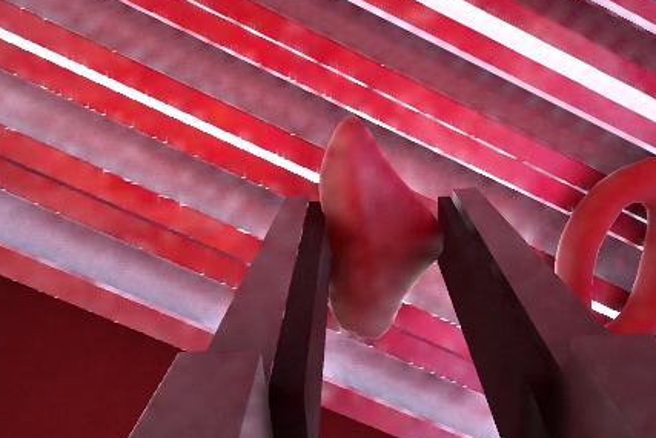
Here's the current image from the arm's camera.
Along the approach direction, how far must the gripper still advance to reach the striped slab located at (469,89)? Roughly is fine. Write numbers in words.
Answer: Six centimetres.
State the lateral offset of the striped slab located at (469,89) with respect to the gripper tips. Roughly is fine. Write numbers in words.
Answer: Three centimetres right.
